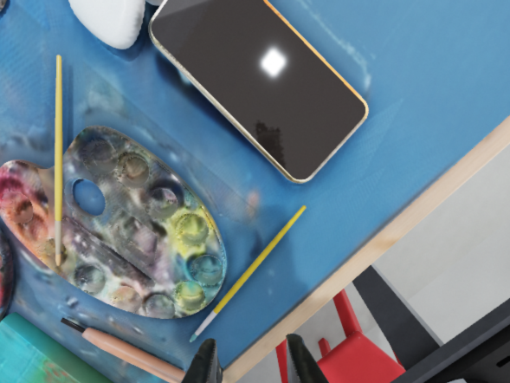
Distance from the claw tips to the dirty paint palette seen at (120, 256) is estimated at one hundred seventy-six millimetres.
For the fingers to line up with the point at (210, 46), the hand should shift twenty-three millimetres to the left.
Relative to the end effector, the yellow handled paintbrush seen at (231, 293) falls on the left.
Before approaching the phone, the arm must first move seventeen millimetres to the right and one hundred seven millimetres up.
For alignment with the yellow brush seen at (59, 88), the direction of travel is left.
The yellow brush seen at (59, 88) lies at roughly one hundred eighty-six millimetres from the camera.
